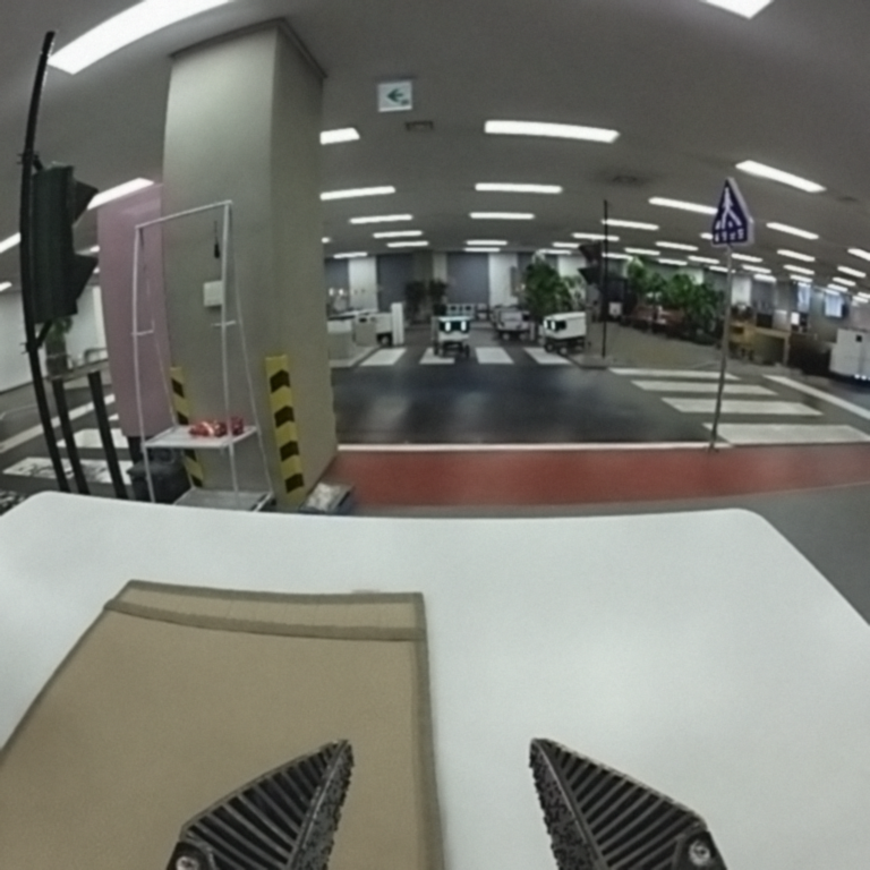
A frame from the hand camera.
> Move the jaws to point at the spot at pixel (x=397, y=769): how far each way in mm? Answer in JSON. Count right and up as positive.
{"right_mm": -25, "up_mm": -140}
> Move the jaws to point at the spot at pixel (x=402, y=837): how far each way in mm? Answer in JSON. Use signs: + is right and up.
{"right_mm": -20, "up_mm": -146}
> Move the jaws to point at the spot at pixel (x=306, y=730): how far each way in mm? Answer in JSON. Positive means right and up.
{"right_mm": -89, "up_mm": -138}
